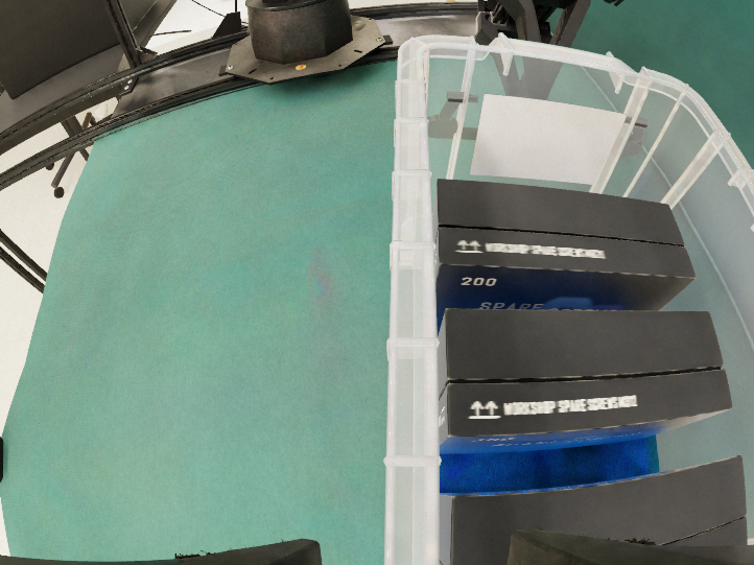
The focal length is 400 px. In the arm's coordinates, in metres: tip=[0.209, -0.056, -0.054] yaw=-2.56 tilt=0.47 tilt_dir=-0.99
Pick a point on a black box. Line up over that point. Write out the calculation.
Black box: at (639, 350)
Where the gripper would land: (399, 547)
Gap right in the picture ≈ 0.105 m
Gap up in the picture ≈ 0.064 m
Picture right, in the arm's axes = (cos(yaw), sin(yaw)) = (cos(-2.56), sin(-2.56)) = (-0.836, -0.549)
Picture up, in the arm's axes = (-sin(yaw), cos(yaw)) = (0.549, -0.836)
Move = gap right × picture right + gap up × picture up = 0.105 × (-0.836, -0.549) + 0.064 × (0.549, -0.836) = (-0.053, -0.111) m
New position = tip + move = (0.209, -0.056) + (-0.053, -0.111) = (0.156, -0.167) m
Distance to move = √((-0.053)² + (-0.111)²) = 0.123 m
Already lined up (within 0.02 m)? 0.123 ≥ 0.02, so no
